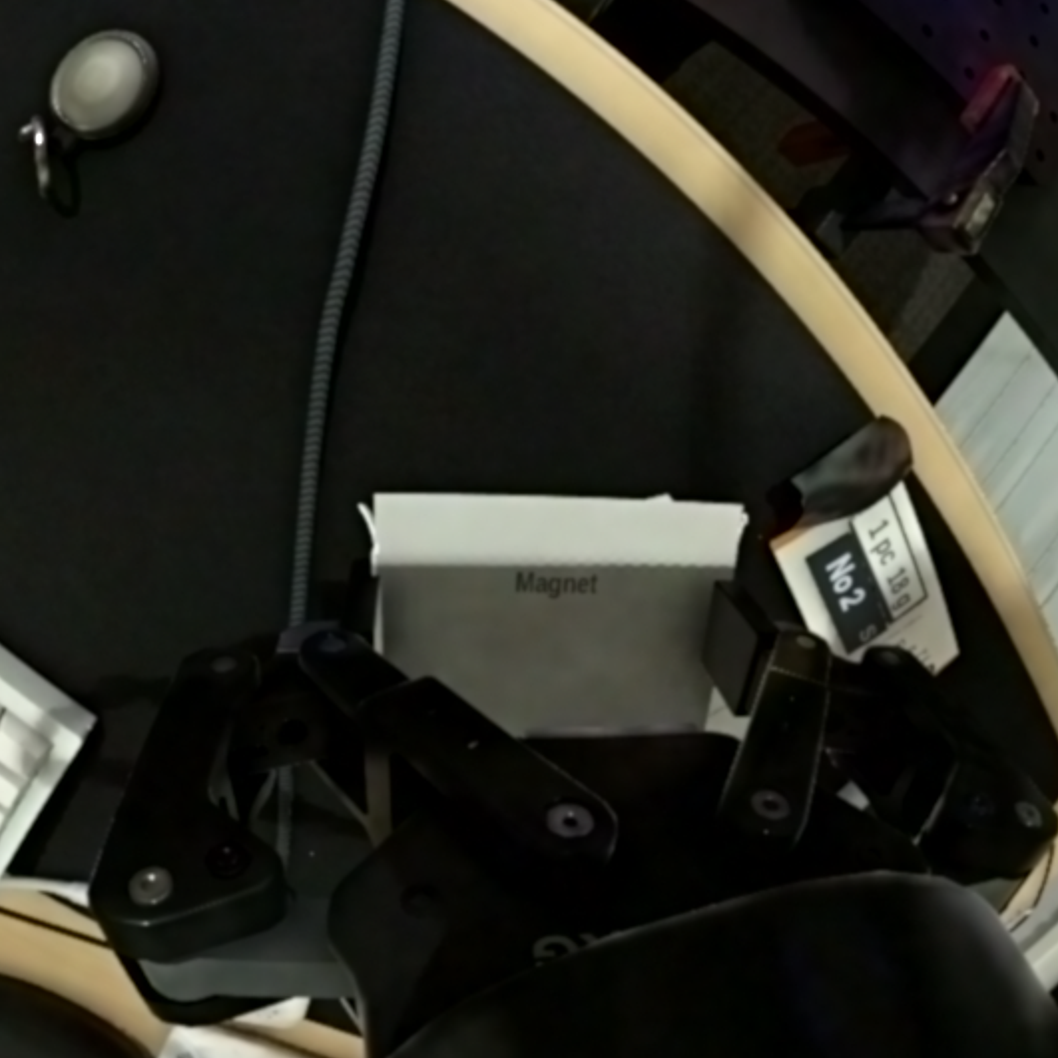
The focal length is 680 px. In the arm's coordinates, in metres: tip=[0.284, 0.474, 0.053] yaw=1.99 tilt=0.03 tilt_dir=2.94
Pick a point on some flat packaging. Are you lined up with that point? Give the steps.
Flat packaging: pixel (871, 558)
Where the gripper would land: (514, 521)
Gap right in the picture ≈ 0.134 m
Gap up in the picture ≈ -0.007 m
Picture right, in the arm's axes = (cos(yaw), sin(yaw)) = (cos(1.99), sin(1.99)) = (-0.407, 0.913)
Picture up, in the arm's axes = (-sin(yaw), cos(yaw)) = (-0.913, -0.407)
Move = gap right × picture right + gap up × picture up = 0.134 × (-0.407, 0.913) + (-0.007) × (-0.913, -0.407) = (-0.048, 0.125) m
Goal = tip + move = (0.284, 0.474) + (-0.048, 0.125) = (0.236, 0.599) m
Length of the move = √((-0.048)² + 0.125²) = 0.134 m
Lined up (within 0.02 m)? 0.134 ≥ 0.02, so no
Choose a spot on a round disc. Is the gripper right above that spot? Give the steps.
Round disc: pixel (128, 76)
Where the gripper would land: (514, 521)
Gap right in the picture ≈ -0.115 m
Gap up in the picture ≈ 0.138 m
Picture right, in the arm's axes = (cos(yaw), sin(yaw)) = (cos(1.99), sin(1.99)) = (-0.407, 0.913)
Picture up, in the arm's axes = (-sin(yaw), cos(yaw)) = (-0.913, -0.407)
Move = gap right × picture right + gap up × picture up = -0.115 × (-0.407, 0.913) + 0.138 × (-0.913, -0.407) = (-0.079, -0.161) m
Goal = tip + move = (0.284, 0.474) + (-0.079, -0.161) = (0.205, 0.313) m
Length of the move = √((-0.079)² + (-0.161)²) = 0.179 m
Lined up (within 0.02 m)? 0.179 ≥ 0.02, so no
